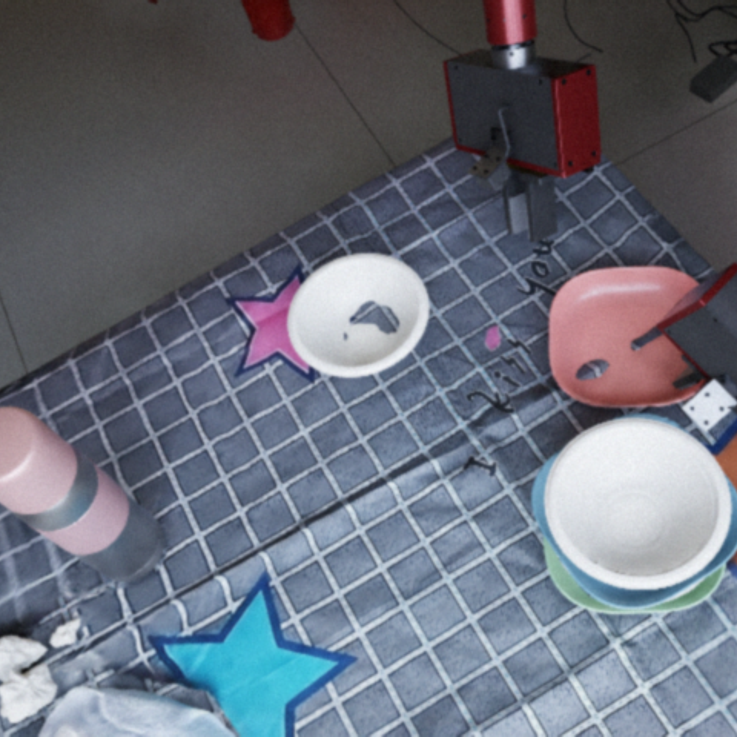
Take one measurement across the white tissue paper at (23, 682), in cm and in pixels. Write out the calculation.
Actual size ≈ 7.1 cm
Endpoints: (1, 638), (37, 710)
Size in the image = √((37 - 1)² + (710 - 638)²) = 80 px
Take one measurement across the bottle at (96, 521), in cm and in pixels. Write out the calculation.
Actual size ≈ 6.7 cm
Endpoints: (70, 552), (124, 490)
Size in the image = √((124 - 70)² + (552 - 490)²) = 82 px
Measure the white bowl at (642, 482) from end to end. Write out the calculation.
Actual size ≈ 13.7 cm
Endpoints: (545, 503), (730, 503)
Size in the image = 730 - 545 = 185 px
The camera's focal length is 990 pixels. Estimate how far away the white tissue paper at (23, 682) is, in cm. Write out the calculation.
Distance from the camera = focal length × actual size / size in the image = 990 × 7.1 / 80 = 87.9 cm
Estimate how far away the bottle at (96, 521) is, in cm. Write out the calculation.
Distance from the camera = focal length × actual size / size in the image = 990 × 6.7 / 82 = 80.9 cm
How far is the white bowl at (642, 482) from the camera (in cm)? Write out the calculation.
Distance from the camera = focal length × actual size / size in the image = 990 × 13.7 / 185 = 73.3 cm
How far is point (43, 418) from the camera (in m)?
1.002
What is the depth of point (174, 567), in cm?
90.9
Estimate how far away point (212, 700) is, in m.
0.841
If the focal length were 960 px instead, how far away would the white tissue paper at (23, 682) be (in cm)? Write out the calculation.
Distance from the camera = focal length × actual size / size in the image = 960 × 7.1 / 80 = 85.2 cm
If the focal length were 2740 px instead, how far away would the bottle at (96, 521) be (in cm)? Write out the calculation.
Distance from the camera = focal length × actual size / size in the image = 2740 × 6.7 / 82 = 223.9 cm
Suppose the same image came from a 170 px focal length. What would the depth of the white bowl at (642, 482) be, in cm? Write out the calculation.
Distance from the camera = focal length × actual size / size in the image = 170 × 13.7 / 185 = 12.6 cm
